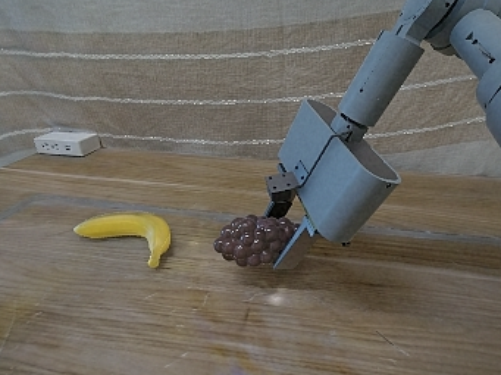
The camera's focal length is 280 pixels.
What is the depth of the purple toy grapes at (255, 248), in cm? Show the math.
Actual size ~ 6.2 cm
Edges: (254, 267), (258, 216)
Size in the image = sqrt((258 - 254)**2 + (267 - 216)**2) = 51 px
Distance from the camera = focal length * actual size / size in the image = 280 * 6.2 / 51 = 34.0 cm
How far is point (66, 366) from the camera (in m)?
0.285
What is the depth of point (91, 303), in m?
0.352
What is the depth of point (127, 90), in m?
0.722
